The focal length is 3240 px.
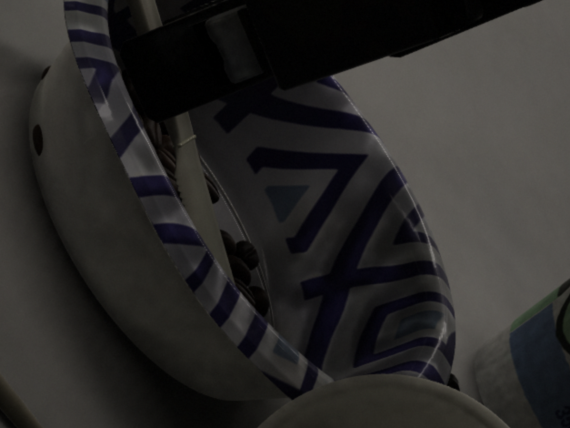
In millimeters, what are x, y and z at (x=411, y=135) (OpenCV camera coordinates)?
(41, -25, 1038)

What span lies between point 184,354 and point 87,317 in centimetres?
2.6

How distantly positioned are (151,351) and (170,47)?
7.4 centimetres

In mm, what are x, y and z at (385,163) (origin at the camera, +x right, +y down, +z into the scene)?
(27, -14, 877)

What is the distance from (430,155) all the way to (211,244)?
0.781 ft

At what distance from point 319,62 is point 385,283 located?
0.132 meters

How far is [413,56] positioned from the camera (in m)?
1.078

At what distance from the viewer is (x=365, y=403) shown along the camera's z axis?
0.759 meters

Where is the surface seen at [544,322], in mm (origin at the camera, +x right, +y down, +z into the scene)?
(77, 32, 964)

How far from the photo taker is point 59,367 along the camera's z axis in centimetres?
76.0

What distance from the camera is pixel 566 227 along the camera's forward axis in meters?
1.119

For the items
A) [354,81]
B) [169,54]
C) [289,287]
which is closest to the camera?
[169,54]

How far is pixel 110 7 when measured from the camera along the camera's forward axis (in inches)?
32.78

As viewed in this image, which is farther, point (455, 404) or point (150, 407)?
point (150, 407)

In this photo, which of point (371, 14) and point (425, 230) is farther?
point (425, 230)

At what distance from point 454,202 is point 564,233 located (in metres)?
0.086

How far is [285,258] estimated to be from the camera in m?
0.873

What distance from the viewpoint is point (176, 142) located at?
809mm

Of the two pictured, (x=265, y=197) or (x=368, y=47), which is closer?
(x=368, y=47)

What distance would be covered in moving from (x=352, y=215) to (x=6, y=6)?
0.111 metres

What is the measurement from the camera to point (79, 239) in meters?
0.785

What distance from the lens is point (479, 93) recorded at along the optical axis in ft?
3.658

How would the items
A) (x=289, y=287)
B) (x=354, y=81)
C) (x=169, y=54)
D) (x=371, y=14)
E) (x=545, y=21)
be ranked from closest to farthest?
(x=371, y=14) < (x=169, y=54) < (x=289, y=287) < (x=354, y=81) < (x=545, y=21)
